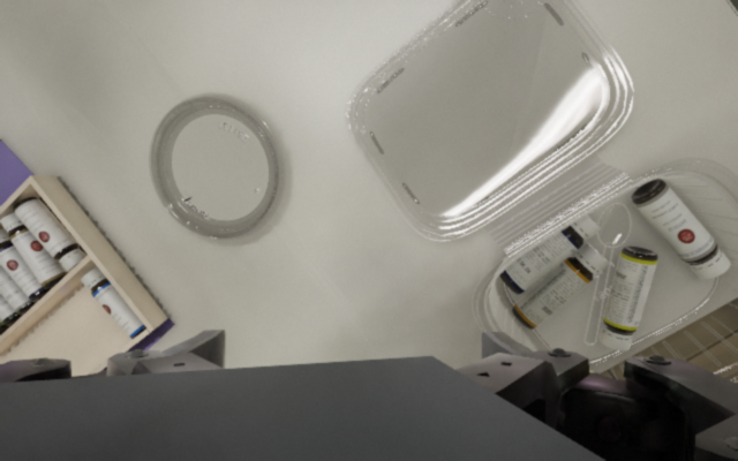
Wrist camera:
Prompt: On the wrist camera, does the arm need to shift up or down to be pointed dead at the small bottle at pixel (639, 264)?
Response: up

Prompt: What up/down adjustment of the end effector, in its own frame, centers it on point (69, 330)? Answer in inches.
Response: down: 2.0 in

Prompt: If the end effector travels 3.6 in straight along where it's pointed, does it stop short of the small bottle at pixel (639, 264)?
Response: yes

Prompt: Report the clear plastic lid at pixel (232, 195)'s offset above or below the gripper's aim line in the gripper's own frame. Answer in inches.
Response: up: 3.3 in

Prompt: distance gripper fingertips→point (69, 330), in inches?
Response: ~17.6 in

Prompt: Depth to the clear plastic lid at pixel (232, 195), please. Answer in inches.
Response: ~15.6 in

